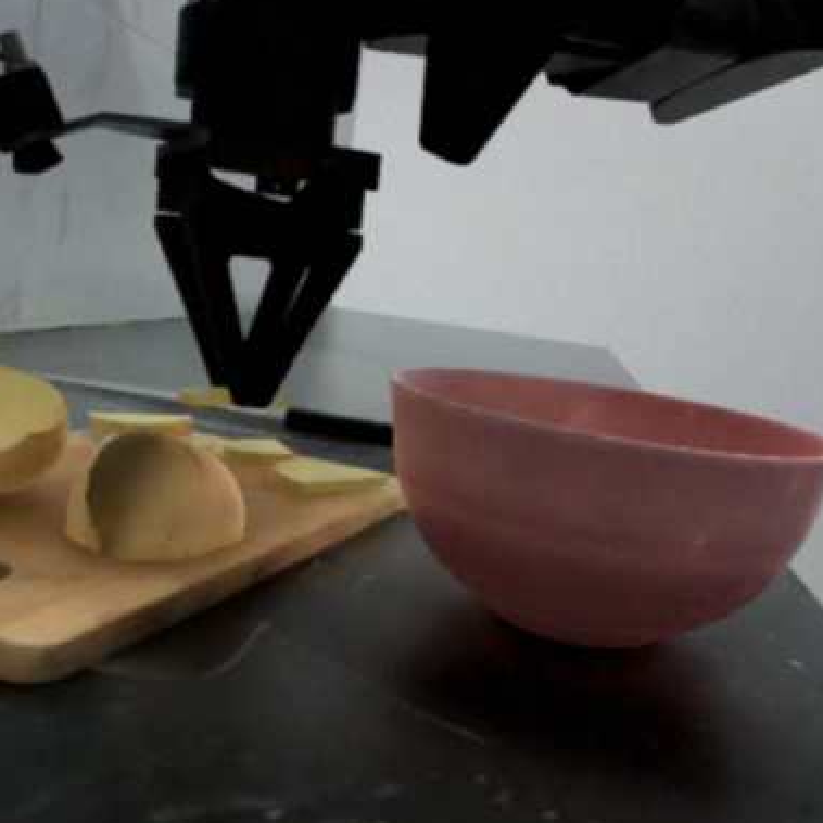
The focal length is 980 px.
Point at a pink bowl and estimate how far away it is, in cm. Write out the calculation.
Location: (678, 539)
Endpoints: (399, 482), (799, 549)
Size in the image = sqrt((799 - 399)^2 + (549 - 482)^2) = 406 px
Real size: about 12.1 cm
Depth = focal length * real size / size in the image = 980 * 12.1 / 406 = 29.2 cm
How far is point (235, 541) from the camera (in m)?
0.335
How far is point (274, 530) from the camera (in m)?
0.355
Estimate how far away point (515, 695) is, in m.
0.269
